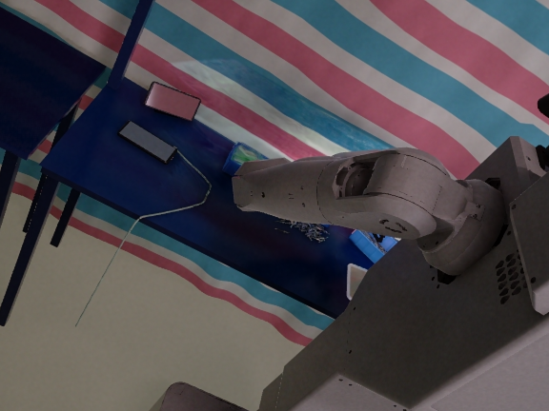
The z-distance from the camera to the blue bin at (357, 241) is 1.66 m.
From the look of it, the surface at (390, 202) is 0.81 m from the camera.
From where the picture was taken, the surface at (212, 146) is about 1.64 m away.
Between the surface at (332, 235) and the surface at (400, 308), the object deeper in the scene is the surface at (332, 235).
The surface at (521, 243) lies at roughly 0.69 m from the camera.
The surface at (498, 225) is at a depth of 0.82 m.
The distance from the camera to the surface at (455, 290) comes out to 0.84 m.
